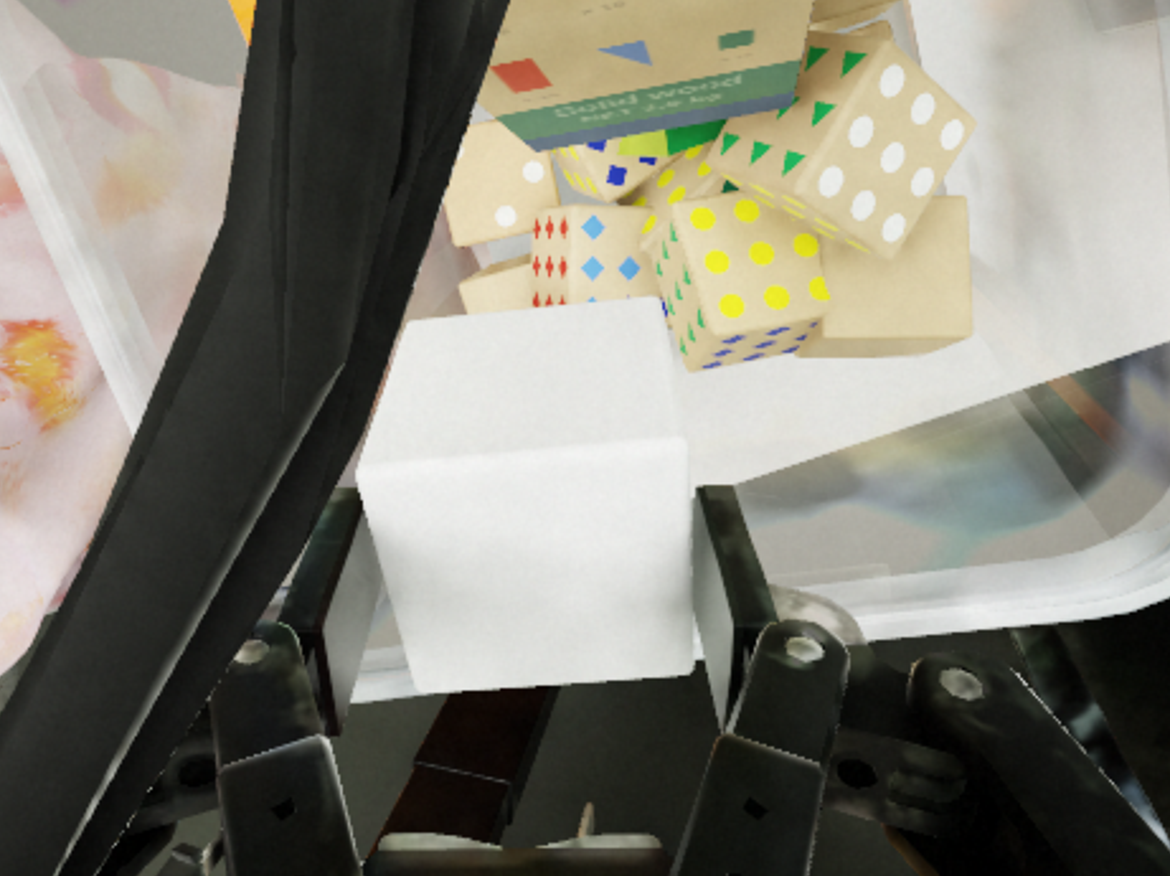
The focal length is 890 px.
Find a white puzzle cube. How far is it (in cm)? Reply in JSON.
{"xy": [587, 547], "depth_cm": 14.9}
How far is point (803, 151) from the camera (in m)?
0.285
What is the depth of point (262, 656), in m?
0.114
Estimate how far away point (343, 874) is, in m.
0.083
